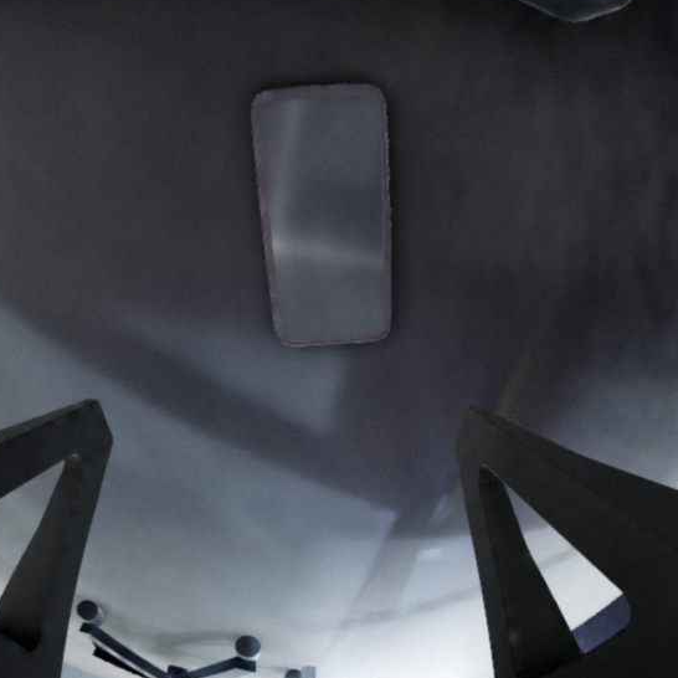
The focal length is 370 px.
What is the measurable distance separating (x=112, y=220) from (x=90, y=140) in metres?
0.057

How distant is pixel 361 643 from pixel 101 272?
2.648 feet

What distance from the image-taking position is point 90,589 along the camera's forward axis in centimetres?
49.1

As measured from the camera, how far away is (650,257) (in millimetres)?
235

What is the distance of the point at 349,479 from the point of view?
1.060 ft

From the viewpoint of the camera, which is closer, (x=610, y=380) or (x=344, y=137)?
(x=344, y=137)

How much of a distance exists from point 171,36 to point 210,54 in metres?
0.029

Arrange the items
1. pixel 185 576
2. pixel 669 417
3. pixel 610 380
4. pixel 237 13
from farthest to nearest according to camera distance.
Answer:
1. pixel 185 576
2. pixel 669 417
3. pixel 610 380
4. pixel 237 13

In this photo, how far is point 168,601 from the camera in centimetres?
48.1

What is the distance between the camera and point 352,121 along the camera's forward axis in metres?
0.180

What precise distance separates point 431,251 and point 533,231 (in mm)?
76

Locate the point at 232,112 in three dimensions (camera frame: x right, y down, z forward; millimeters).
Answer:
(-60, -130, 181)

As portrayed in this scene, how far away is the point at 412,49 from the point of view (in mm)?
167

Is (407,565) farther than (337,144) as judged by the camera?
Yes

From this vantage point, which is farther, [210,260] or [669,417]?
[669,417]

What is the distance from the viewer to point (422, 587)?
0.458 metres

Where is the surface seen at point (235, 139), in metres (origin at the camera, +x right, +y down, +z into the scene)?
(-0.059, -0.115, 0.189)

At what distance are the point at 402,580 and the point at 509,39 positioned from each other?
58.5 centimetres

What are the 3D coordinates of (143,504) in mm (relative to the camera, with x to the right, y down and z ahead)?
(-209, 183, 341)

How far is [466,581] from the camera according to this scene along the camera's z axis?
18.20 inches

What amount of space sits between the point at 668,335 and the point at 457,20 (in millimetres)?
341

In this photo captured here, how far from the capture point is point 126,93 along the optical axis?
0.167 meters

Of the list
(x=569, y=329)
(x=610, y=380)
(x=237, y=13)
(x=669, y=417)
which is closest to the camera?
(x=237, y=13)
